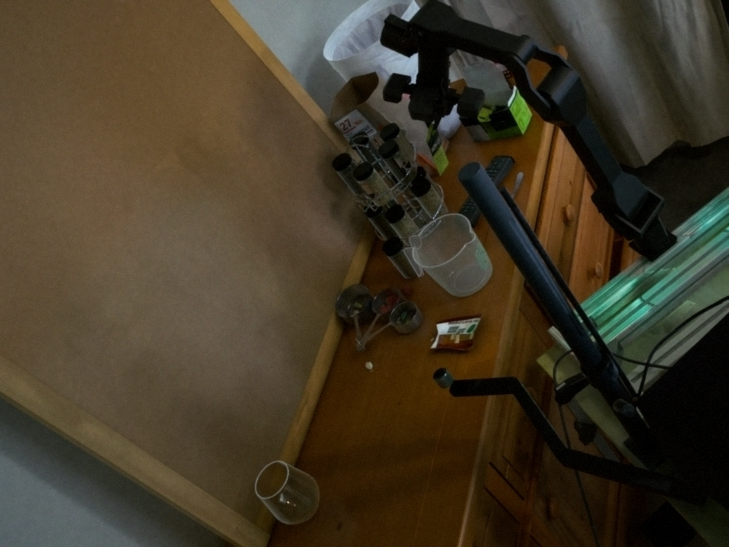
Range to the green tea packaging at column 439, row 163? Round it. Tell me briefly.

About 1.6 m.

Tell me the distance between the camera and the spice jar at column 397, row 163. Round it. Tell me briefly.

Roughly 1.6 m.

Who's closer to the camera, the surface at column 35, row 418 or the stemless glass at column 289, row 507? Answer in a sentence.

The surface at column 35, row 418 is closer.

